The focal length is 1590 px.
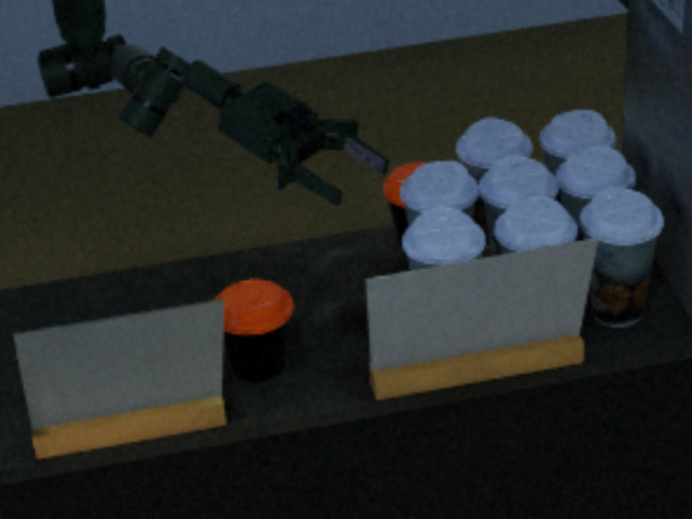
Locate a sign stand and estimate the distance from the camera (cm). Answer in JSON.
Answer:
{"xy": [501, 340], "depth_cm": 177.6}

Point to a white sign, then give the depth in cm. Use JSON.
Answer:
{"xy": [87, 365], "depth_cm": 168.8}

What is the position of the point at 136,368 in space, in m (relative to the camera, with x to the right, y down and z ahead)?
(-0.224, 0.116, 1.701)

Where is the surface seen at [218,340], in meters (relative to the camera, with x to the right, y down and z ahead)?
(-0.137, 0.086, 1.706)

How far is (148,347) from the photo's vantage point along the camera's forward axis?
5.552 feet

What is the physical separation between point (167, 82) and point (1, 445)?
2.071 feet

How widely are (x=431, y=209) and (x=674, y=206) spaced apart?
284mm

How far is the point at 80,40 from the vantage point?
2.359m

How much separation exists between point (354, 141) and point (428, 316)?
1.386ft

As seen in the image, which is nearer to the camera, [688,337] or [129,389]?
[129,389]

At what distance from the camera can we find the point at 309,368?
5.972 ft

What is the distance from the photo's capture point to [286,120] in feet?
6.806

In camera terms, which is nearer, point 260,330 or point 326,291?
point 260,330

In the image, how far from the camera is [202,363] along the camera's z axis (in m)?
1.715

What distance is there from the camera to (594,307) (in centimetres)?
185.6

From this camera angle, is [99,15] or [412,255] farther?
[99,15]

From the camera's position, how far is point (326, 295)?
6.358 feet

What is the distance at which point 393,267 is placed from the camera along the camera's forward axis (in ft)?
6.495

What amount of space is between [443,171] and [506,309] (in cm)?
20.7
